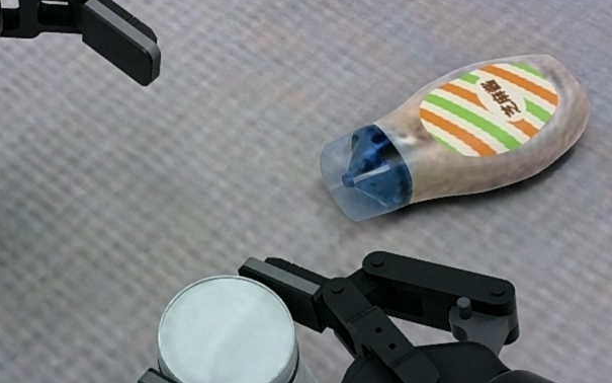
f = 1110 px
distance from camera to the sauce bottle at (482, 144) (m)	0.579
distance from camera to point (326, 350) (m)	0.543
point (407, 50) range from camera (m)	0.670
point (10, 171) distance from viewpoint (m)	0.601
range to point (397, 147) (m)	0.575
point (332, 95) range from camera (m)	0.645
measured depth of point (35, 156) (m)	0.608
